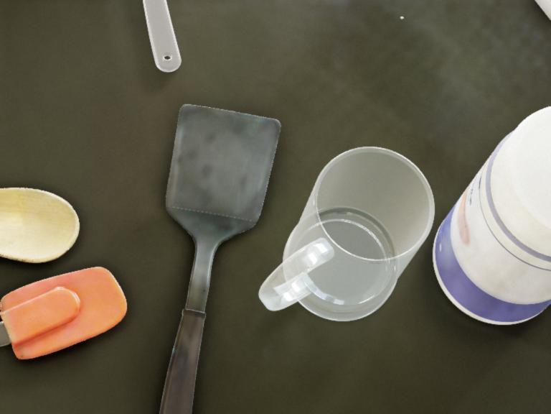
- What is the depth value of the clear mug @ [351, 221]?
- About 119.1 cm.
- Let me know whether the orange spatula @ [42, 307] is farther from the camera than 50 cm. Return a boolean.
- True
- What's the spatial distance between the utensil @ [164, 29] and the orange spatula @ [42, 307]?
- About 26.3 cm.
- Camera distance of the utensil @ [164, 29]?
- About 123.9 cm.
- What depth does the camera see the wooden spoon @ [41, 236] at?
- About 116.5 cm.
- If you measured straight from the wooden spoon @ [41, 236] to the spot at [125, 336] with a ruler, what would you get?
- About 10.4 cm.
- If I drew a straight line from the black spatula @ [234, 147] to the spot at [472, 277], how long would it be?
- About 22.0 cm.
